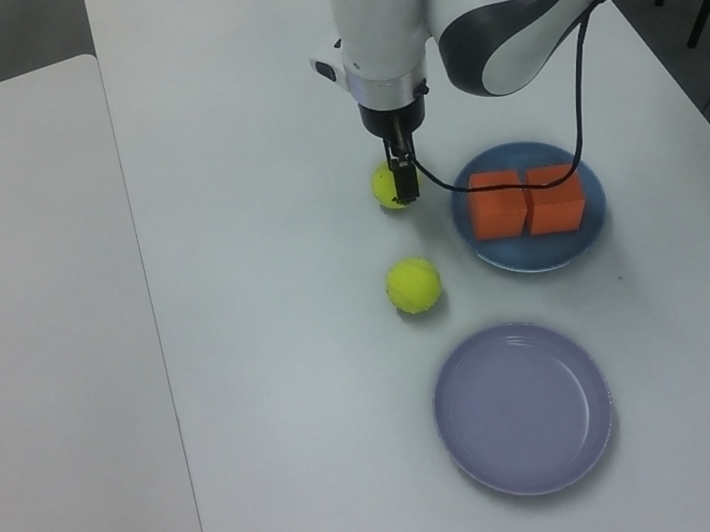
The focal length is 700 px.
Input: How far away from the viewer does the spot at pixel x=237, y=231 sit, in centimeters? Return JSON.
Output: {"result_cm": 97}
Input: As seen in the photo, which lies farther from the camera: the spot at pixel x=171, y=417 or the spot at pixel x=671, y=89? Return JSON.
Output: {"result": "spot at pixel x=671, y=89"}
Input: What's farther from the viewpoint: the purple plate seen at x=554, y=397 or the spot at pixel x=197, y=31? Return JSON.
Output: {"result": "spot at pixel x=197, y=31"}
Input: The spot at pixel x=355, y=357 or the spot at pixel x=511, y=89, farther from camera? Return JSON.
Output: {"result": "spot at pixel x=355, y=357"}
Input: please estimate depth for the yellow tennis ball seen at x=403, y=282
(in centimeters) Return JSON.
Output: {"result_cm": 82}
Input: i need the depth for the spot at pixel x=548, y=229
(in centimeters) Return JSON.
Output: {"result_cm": 88}
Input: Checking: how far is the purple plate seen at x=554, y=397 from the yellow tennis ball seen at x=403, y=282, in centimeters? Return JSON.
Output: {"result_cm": 22}
